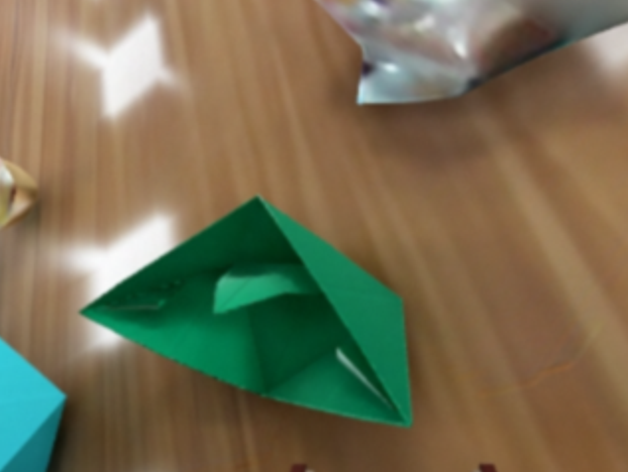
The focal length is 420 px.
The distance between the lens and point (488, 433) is 16.5 centimeters.
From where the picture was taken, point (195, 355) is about 22.6 centimeters away.
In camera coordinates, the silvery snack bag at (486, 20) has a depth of 16.5 centimeters.
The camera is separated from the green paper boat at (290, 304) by 23.1 centimeters.
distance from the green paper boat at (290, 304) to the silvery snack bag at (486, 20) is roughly 16.7 centimeters
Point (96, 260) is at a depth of 34.7 centimeters.
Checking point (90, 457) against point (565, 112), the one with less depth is point (565, 112).
